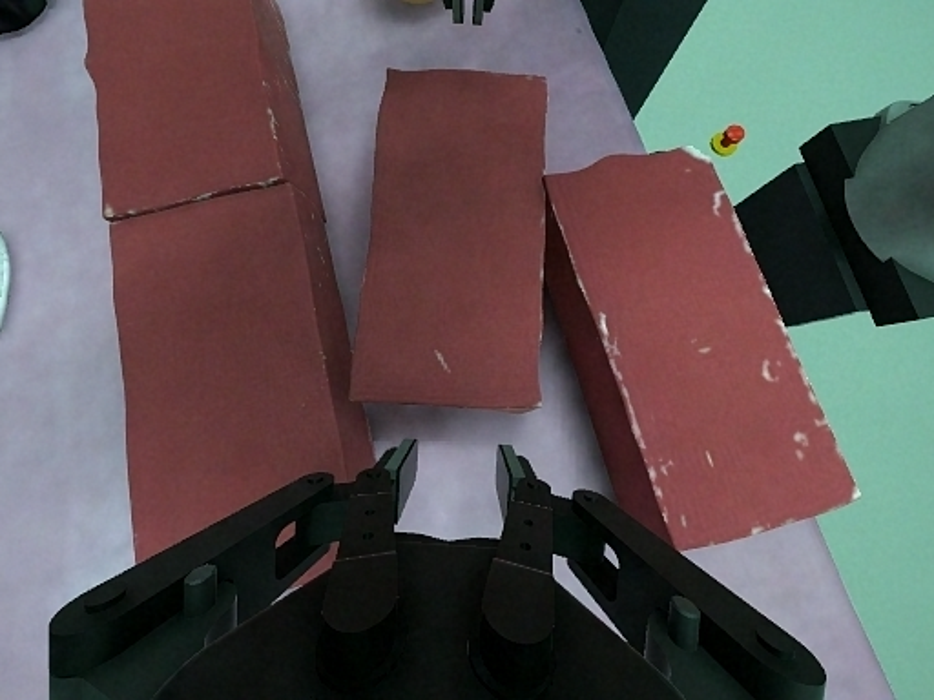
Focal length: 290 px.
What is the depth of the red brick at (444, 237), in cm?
18.9
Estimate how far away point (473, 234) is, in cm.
18.6
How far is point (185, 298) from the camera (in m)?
0.173
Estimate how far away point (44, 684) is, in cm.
18.5
